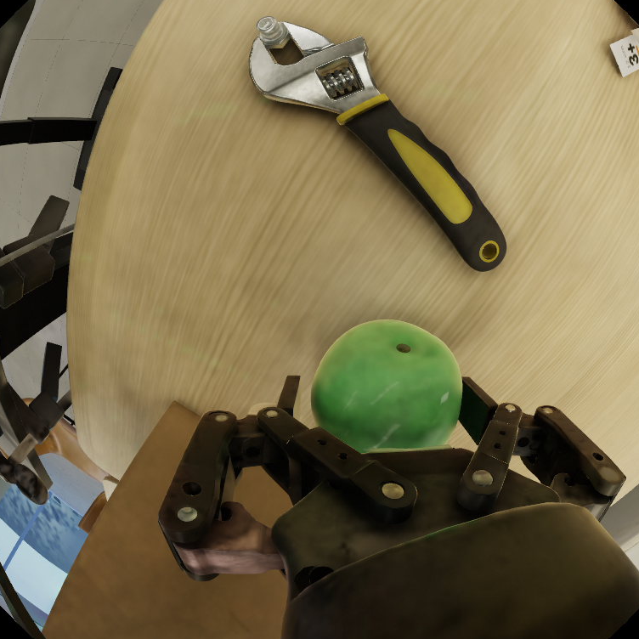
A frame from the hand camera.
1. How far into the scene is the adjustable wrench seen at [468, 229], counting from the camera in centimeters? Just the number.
12.5
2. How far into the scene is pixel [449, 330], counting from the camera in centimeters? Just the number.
16.9
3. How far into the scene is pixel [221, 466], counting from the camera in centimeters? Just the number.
8.2
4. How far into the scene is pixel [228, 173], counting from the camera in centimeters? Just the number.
14.1
